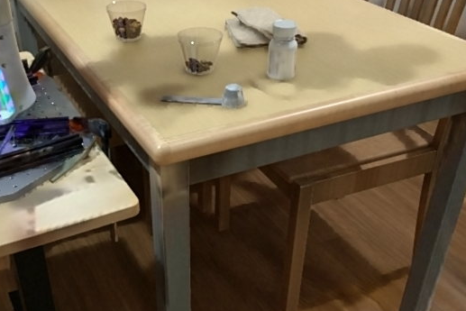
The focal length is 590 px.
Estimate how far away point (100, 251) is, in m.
1.926
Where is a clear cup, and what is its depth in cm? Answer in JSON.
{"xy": [197, 39], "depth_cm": 115.3}
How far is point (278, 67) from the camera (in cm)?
107.9
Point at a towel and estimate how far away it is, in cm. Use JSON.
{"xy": [245, 36], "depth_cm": 125.4}
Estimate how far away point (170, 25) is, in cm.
136.6
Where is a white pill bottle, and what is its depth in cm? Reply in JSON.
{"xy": [276, 70], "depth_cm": 108.5}
